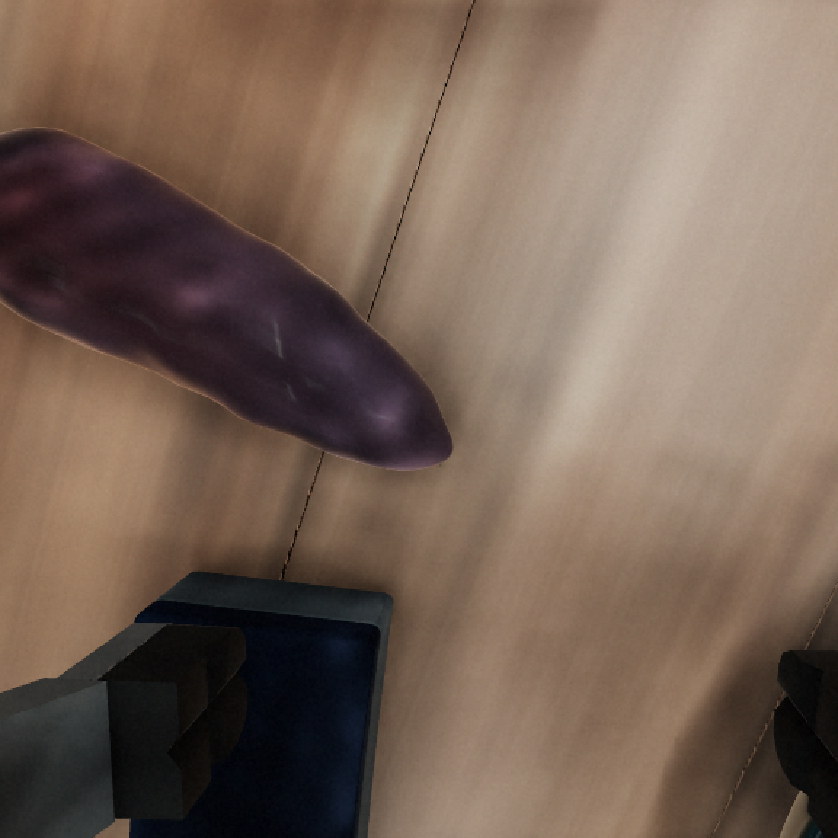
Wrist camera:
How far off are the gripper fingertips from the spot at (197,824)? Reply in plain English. Roughly 0.125 meters.
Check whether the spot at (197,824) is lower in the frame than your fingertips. Yes.
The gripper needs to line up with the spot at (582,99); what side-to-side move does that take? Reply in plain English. From here, 0.018 meters to the right.
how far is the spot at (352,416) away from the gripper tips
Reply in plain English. It's 0.072 meters.
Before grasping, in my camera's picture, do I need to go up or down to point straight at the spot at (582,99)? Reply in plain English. Go up to aim at the spot at (582,99).
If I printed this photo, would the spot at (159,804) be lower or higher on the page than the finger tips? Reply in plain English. In the photo, the spot at (159,804) appears lower than the finger tips.
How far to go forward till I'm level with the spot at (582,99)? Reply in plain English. 0.080 meters more.
